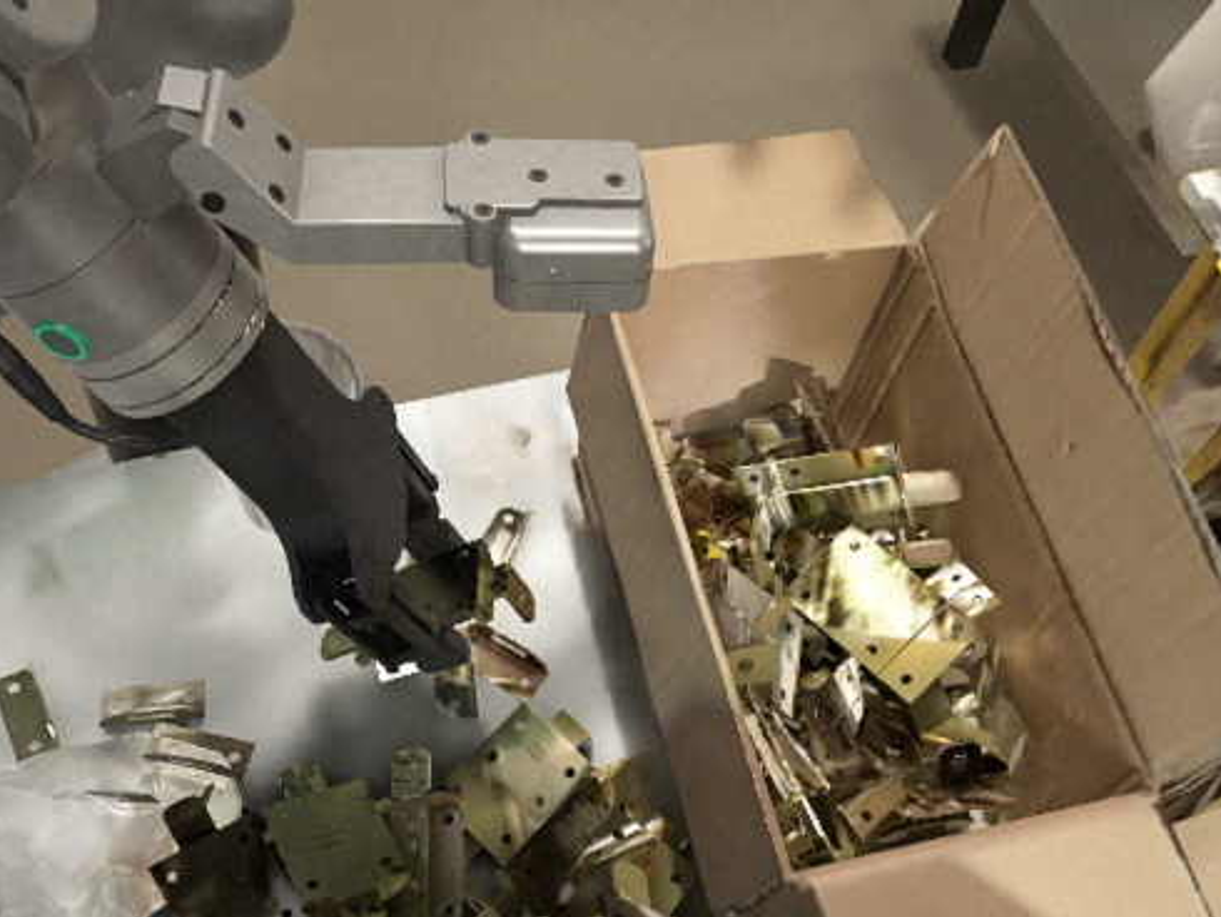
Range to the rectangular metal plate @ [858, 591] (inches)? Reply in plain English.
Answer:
From the lens, the rectangular metal plate @ [858, 591] is about 20.5 in away.
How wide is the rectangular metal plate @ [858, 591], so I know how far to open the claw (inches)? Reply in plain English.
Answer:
Measured across, the rectangular metal plate @ [858, 591] comes to 1.6 in.
